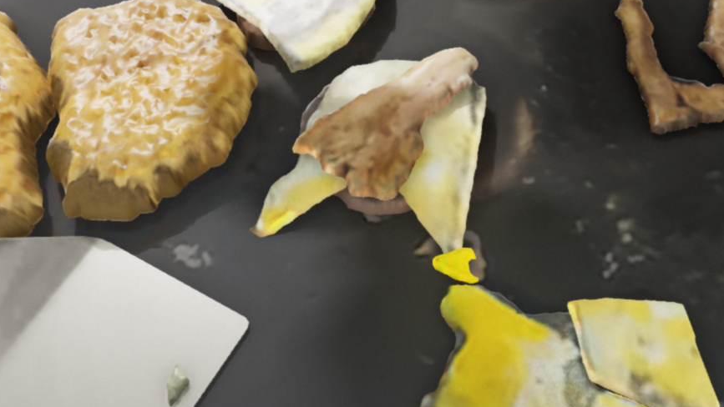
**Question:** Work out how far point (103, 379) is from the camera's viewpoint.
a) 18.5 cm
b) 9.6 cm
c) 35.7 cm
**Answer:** c

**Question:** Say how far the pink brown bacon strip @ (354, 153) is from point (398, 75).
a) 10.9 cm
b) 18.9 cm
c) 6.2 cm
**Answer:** c

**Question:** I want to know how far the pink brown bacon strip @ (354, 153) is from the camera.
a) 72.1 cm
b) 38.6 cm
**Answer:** b

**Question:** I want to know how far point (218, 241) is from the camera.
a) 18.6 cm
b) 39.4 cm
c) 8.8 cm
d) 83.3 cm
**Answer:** b

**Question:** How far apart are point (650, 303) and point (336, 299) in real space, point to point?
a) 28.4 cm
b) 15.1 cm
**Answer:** b

